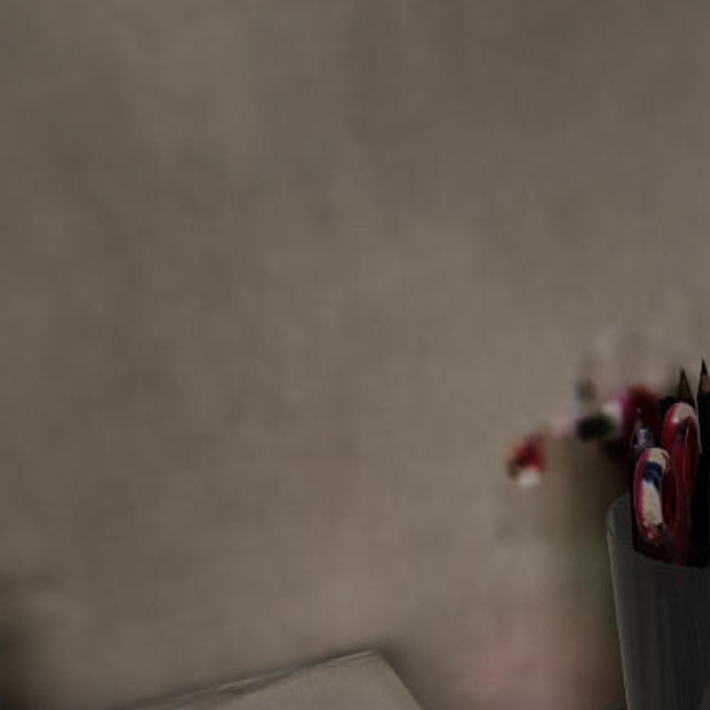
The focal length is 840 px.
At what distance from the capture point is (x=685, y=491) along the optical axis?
0.35 metres

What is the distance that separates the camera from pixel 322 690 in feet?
1.10

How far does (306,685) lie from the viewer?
0.34m

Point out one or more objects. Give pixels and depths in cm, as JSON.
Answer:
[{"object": "red scissors", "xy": [679, 443], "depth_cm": 34.3}]

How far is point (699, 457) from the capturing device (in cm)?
37.0

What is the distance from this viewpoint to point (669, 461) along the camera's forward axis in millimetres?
326

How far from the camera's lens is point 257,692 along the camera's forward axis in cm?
33.5
